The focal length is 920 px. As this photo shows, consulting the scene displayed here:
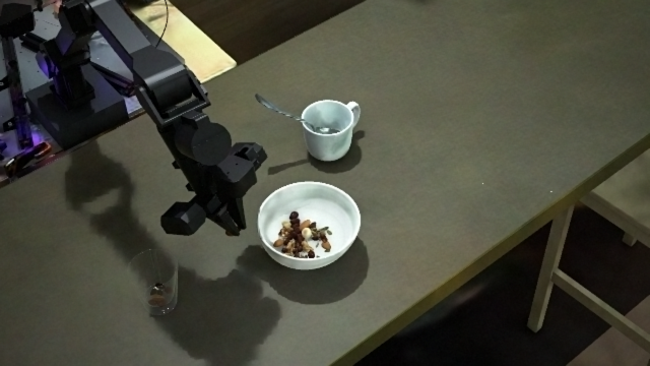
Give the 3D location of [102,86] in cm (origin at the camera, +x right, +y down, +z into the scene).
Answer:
(-43.1, -18.5, 177.9)

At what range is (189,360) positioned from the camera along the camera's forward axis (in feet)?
4.409

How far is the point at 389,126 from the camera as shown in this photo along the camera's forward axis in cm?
167.7

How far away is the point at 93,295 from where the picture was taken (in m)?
1.430

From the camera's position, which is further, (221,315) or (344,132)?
(344,132)

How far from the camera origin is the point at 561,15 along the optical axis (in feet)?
6.216

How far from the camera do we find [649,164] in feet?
6.524

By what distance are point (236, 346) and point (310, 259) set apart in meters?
0.167

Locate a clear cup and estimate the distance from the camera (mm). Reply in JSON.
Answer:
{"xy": [164, 267], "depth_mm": 1401}

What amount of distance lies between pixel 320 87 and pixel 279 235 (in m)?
0.393

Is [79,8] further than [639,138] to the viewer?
No

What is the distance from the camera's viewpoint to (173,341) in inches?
53.85

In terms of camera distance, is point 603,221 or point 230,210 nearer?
point 230,210

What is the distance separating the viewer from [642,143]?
5.393ft

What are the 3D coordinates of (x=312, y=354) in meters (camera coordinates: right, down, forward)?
(-0.019, 0.250, 1.346)

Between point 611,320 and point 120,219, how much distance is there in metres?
1.212

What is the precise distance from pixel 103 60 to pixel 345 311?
850mm

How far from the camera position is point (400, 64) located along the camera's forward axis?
1799mm

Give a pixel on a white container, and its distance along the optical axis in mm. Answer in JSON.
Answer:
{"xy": [338, 119], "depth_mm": 1636}

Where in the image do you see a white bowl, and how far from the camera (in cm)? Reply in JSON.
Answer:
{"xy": [346, 216], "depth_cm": 146.9}
